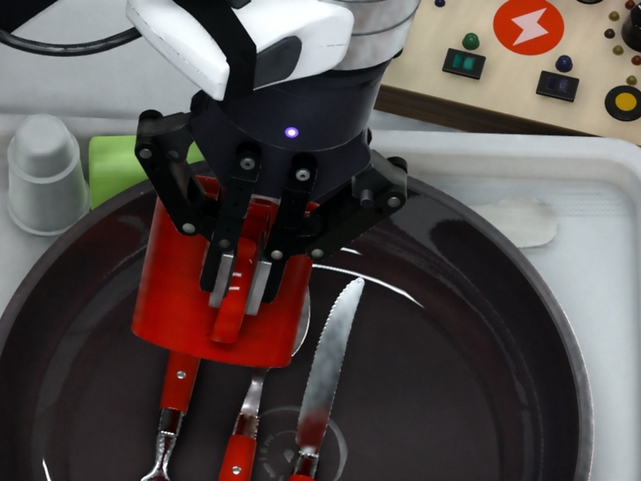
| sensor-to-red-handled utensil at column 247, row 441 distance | 1.6 m |
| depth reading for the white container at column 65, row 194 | 1.6 m |
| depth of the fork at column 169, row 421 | 1.6 m |
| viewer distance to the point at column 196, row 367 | 1.6 m |
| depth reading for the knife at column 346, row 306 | 1.6 m |
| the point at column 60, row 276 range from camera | 1.6 m |
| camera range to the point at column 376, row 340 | 1.6 m |
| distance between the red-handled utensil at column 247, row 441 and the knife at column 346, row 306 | 0.1 m |
